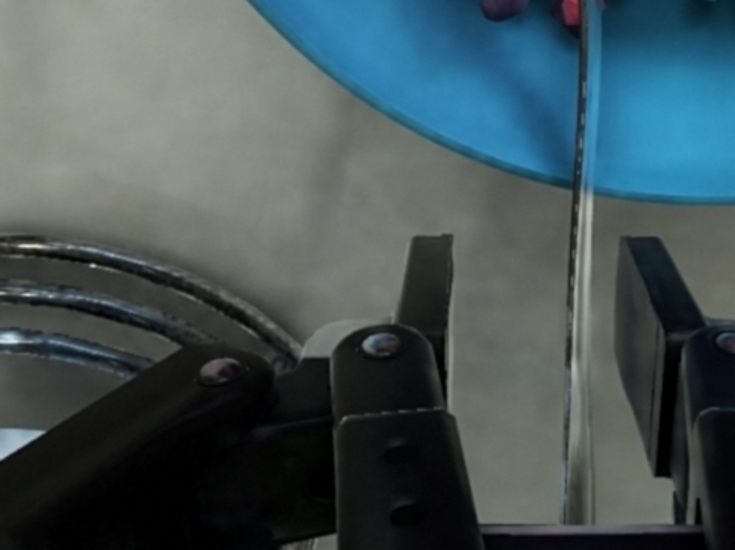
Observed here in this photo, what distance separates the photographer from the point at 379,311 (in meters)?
0.29

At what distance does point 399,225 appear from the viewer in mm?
263

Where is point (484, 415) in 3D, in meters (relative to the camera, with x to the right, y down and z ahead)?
(0.037, 0.043, 0.316)

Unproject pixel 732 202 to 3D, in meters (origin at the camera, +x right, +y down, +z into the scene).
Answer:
(0.061, -0.012, 0.163)

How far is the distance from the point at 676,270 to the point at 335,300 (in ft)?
0.49

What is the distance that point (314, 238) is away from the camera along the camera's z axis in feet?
0.88

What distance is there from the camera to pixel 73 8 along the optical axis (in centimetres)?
22.5

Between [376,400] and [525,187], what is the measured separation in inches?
5.93

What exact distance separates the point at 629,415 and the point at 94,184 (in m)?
0.17

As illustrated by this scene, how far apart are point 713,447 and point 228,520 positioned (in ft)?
0.18

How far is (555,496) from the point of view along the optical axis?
34.3 cm

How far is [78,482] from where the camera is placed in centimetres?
10.0

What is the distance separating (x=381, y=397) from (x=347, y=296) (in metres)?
0.17

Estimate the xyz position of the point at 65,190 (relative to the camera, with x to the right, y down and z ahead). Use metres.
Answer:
(-0.076, -0.022, 0.263)

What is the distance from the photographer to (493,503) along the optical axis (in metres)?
0.35

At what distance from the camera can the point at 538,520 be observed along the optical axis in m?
0.35

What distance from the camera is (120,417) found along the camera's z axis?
0.360 ft
